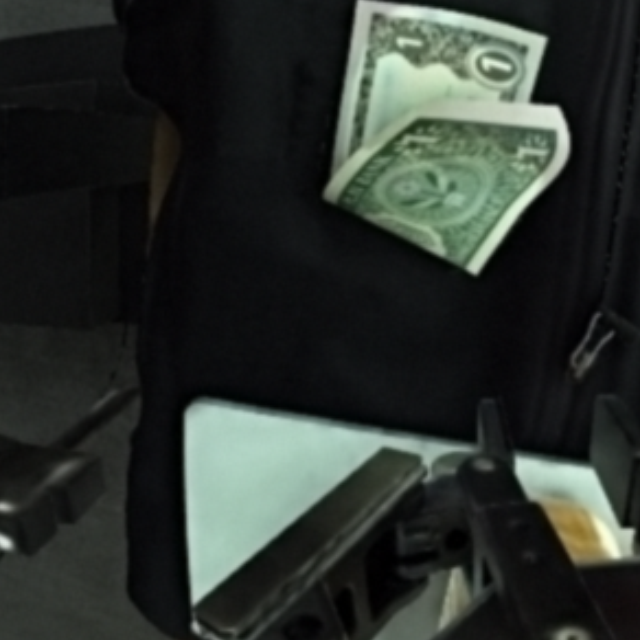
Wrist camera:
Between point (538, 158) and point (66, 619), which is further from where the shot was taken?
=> point (66, 619)
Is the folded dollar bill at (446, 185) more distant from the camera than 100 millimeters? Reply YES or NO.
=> YES
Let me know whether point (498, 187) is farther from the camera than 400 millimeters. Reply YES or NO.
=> NO
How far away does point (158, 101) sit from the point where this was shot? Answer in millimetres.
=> roughly 225 millimeters
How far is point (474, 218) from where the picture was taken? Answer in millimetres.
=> roughly 200 millimeters
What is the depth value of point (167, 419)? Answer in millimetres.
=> roughly 260 millimeters
